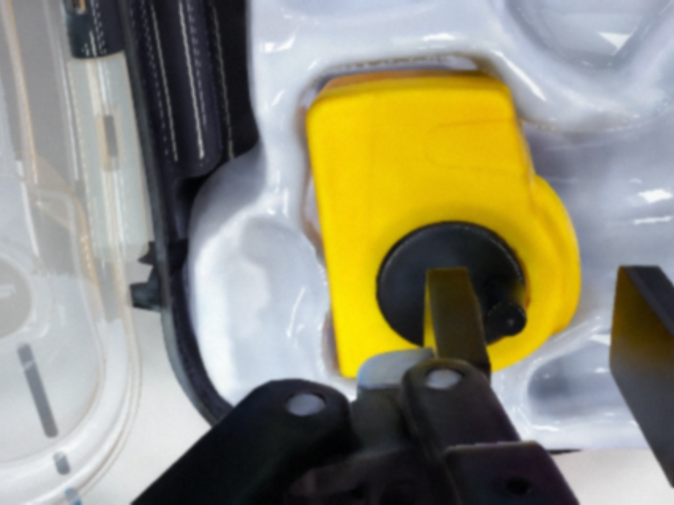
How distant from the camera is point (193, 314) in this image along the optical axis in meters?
0.208

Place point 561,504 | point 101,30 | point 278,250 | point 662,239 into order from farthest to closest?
point 662,239 → point 278,250 → point 101,30 → point 561,504

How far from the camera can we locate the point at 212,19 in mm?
217

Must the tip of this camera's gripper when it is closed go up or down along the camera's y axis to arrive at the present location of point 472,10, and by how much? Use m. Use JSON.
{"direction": "up", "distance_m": 0.057}

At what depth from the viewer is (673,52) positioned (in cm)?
18.9

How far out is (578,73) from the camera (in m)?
0.195

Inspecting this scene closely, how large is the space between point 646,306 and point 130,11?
108mm

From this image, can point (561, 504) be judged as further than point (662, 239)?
No

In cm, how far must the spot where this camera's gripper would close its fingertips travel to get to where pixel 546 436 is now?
4.8

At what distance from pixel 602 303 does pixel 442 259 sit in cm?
4.0

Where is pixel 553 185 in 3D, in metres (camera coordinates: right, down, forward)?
(0.051, -0.016, 0.221)

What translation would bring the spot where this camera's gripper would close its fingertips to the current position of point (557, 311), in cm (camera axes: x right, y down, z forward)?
(0.9, 0.0, 2.3)

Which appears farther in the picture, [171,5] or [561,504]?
[171,5]

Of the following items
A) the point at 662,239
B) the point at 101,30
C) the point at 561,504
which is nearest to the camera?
the point at 561,504

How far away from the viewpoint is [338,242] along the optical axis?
0.628ft

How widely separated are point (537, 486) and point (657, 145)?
134mm

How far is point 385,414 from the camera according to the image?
0.126 metres

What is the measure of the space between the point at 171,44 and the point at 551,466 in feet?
0.420

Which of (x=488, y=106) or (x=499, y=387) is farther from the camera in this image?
(x=499, y=387)

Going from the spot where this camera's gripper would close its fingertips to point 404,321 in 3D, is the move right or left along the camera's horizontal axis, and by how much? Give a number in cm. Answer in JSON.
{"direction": "left", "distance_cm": 2.2}

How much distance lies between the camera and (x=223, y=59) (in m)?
0.221

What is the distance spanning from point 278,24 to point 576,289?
8.1 cm

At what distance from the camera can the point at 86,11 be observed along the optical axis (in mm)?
177

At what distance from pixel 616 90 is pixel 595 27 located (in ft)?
0.048

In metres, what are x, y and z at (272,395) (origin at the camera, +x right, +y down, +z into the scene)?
(-0.008, 0.018, 0.121)

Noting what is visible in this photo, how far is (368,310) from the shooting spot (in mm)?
197

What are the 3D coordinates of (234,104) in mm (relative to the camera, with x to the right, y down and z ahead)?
(-24, -35, 225)
